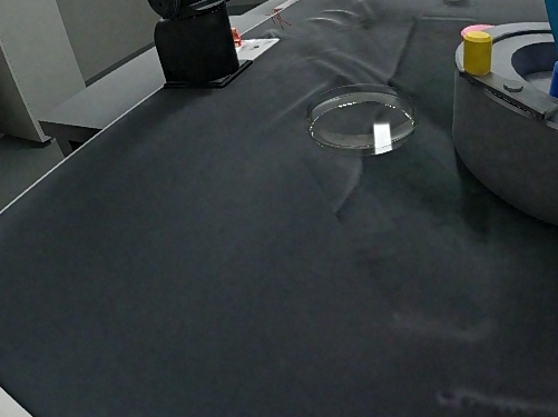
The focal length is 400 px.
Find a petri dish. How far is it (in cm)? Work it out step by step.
Location: (342, 113)
Edges: (304, 120), (418, 120)
Apparent size = 418 - 304 = 114 px
Real size: about 9.2 cm
Distance = focal length * real size / apparent size = 400 * 9.2 / 114 = 32.3 cm
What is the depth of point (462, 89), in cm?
24.6
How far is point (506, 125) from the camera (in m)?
0.20
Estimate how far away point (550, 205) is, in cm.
19.5
